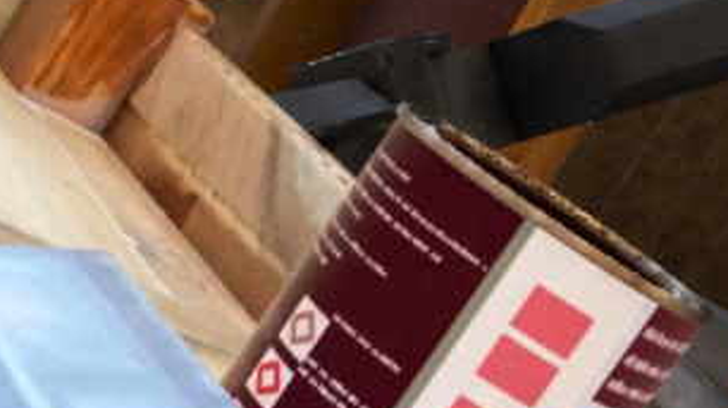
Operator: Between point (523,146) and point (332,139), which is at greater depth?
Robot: Looks like point (523,146).
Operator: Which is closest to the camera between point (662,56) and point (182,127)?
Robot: Point (182,127), by the look of it.
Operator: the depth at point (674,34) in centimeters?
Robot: I'd estimate 123.4 cm.
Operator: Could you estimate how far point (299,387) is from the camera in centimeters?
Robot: 45.0 cm from the camera.
